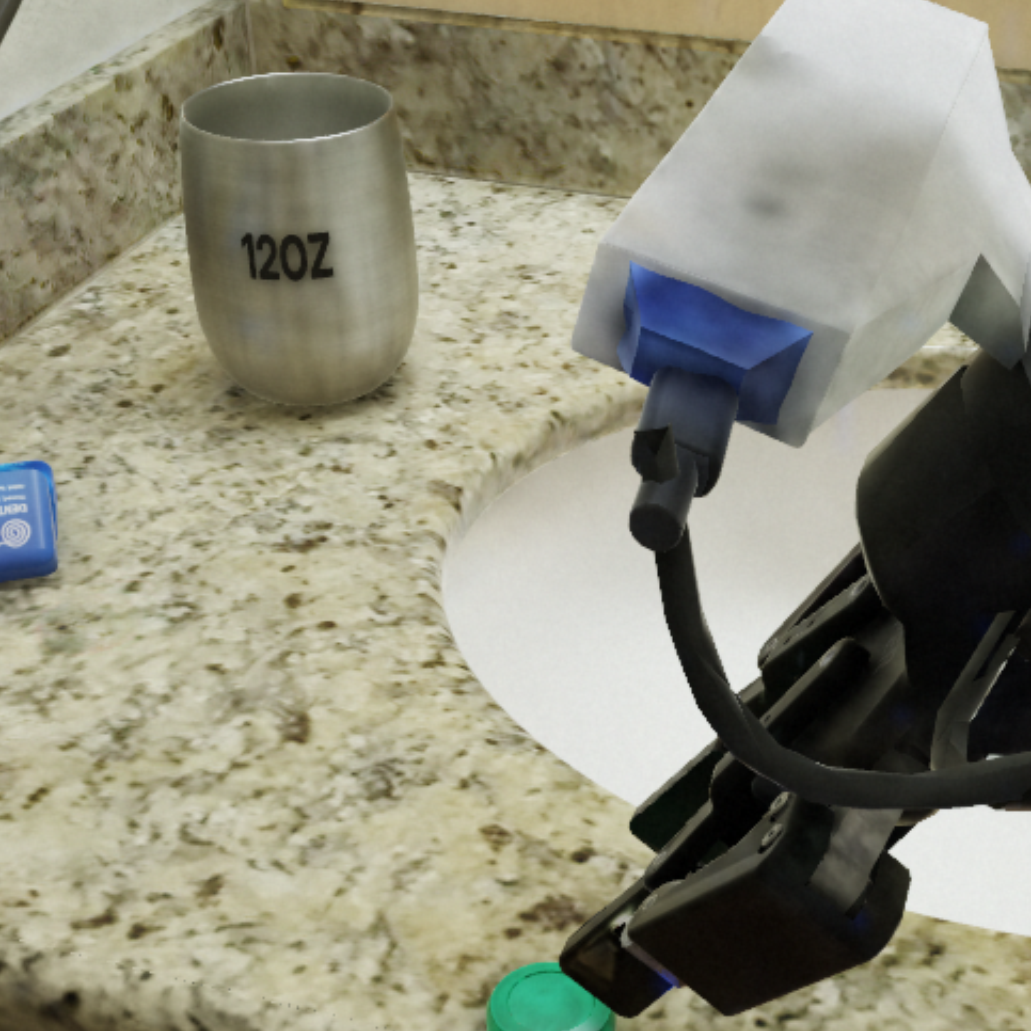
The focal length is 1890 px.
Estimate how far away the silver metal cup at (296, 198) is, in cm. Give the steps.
Real span ≈ 12.9 cm
Edges: (282, 73), (319, 405)
Span in the image = √((319 - 282)² + (405 - 73)²) = 334 px
Depth = focal length · real span / span in the image = 1890 · 12.9 / 334 = 73.0 cm
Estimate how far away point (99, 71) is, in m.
0.83
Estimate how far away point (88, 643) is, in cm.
60.8
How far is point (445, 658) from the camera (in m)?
0.60
